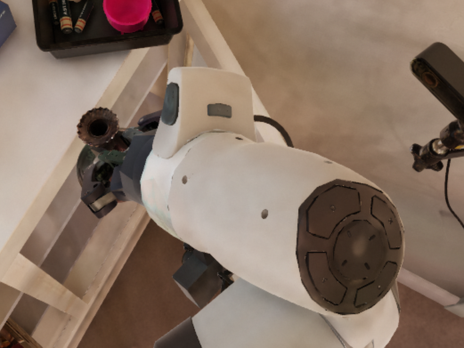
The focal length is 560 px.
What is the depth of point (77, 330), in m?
1.590
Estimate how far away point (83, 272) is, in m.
1.572
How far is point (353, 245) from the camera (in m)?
0.284
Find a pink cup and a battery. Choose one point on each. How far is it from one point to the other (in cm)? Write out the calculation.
Pink cup: pixel (119, 1), depth ≈ 70.0 cm
Battery: pixel (65, 13), depth ≈ 69.1 cm
Gap across the image ≈ 6.9 cm
Depth gap = 70.0 − 69.1 = 0.9 cm
Total distance = √(gap across the image² + depth gap²) = √(6.9² + 0.9²) = 7.0 cm
